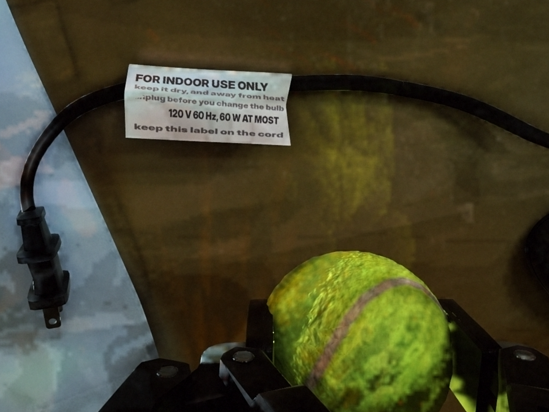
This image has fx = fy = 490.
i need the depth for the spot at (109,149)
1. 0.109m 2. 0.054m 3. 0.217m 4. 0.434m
3.
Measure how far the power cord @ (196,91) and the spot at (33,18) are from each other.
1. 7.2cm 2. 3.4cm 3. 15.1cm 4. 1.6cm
1.
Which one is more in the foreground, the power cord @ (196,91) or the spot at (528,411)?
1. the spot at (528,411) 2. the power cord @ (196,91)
1.
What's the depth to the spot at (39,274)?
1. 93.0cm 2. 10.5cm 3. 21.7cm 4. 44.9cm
3.
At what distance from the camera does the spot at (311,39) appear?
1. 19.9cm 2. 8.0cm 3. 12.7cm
1.
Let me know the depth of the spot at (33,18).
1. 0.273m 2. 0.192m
2.
